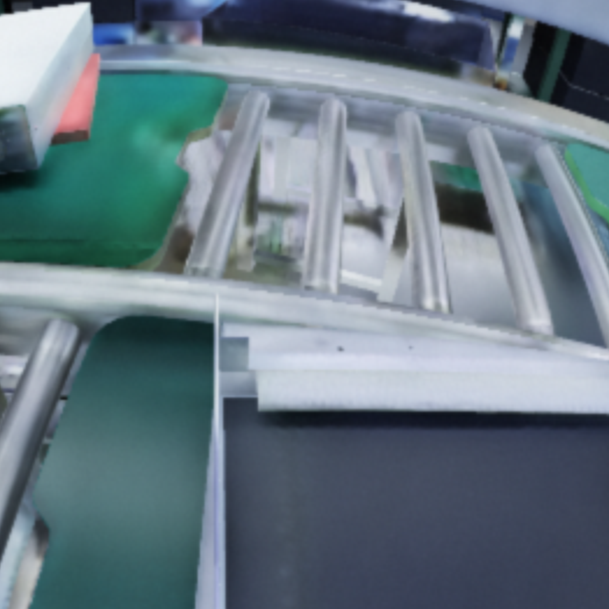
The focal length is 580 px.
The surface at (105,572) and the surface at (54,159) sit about 20.0 inches from each other.
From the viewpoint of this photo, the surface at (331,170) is 27.3 inches away.
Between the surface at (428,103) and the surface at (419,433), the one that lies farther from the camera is the surface at (428,103).
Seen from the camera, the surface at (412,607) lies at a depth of 8.9 inches.
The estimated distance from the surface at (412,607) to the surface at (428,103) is 30.3 inches.
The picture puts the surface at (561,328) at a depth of 66.1 inches.
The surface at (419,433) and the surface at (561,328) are 61.6 inches apart.
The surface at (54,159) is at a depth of 25.4 inches.
